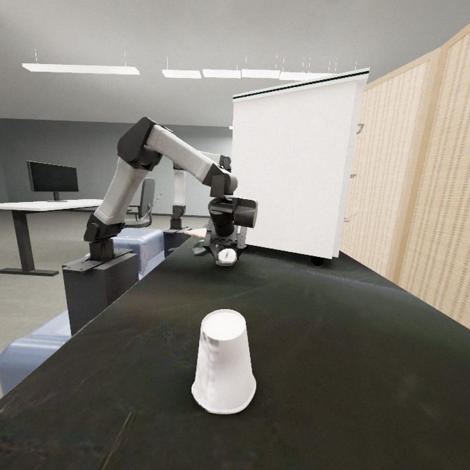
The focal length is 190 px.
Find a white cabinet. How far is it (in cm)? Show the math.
Pixel: (298, 200)
Endpoints: (284, 250), (301, 81)
Size in pixels = √((301 − 284)² + (250 − 81)²) = 170 px
Real size ≈ 52.3 cm
Distance from the camera = focal length × real size / size in pixels = 190 × 52.3 / 170 = 58.5 cm
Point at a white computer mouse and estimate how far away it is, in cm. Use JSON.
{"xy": [224, 256], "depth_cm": 59.3}
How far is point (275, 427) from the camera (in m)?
0.19
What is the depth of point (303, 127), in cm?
56.6
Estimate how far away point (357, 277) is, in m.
0.55
